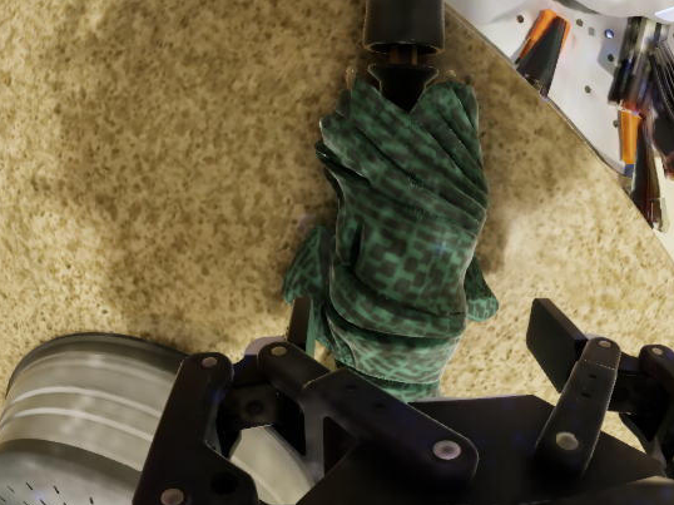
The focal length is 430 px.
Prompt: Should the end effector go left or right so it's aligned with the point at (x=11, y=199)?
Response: The point at (x=11, y=199)? left.

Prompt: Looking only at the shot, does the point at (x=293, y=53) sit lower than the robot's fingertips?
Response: No.

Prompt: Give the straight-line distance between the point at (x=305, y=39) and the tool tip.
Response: Something like 12.9cm.

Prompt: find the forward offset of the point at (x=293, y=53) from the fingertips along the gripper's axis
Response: Something like 4.2cm.

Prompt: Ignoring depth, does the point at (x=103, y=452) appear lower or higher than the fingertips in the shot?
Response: In the shot, the point at (x=103, y=452) appears lower than the fingertips.

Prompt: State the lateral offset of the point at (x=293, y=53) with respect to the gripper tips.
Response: Should be 5.5cm to the left.

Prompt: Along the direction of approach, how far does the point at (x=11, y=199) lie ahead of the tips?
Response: I'd say 4.1cm.

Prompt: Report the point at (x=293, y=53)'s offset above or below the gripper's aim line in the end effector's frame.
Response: Move 10.4cm up.

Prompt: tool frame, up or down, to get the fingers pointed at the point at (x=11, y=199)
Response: It's up in the gripper's frame.

